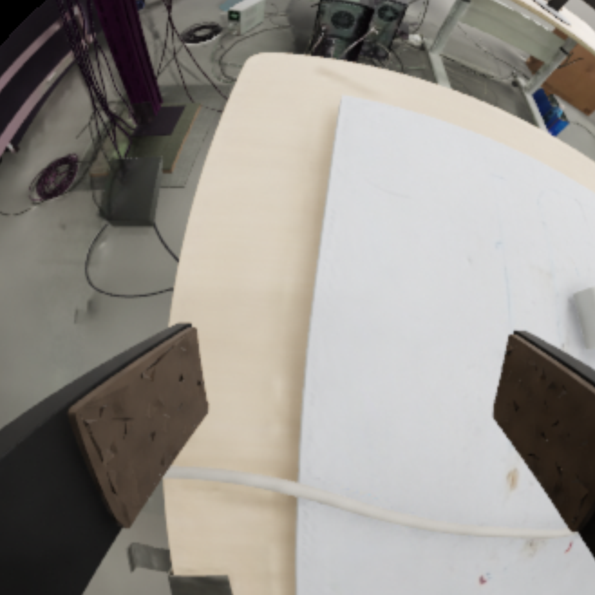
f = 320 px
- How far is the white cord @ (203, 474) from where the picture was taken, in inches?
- The white cord @ (203, 474) sits about 5.9in away.
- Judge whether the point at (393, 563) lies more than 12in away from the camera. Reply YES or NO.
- NO
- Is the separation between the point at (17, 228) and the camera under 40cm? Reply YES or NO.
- NO
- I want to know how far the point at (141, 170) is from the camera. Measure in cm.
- It's about 89.7cm away.
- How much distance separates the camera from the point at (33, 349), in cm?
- Roughly 77.8cm.
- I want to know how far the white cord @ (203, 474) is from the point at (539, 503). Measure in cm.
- I get 23.0cm.
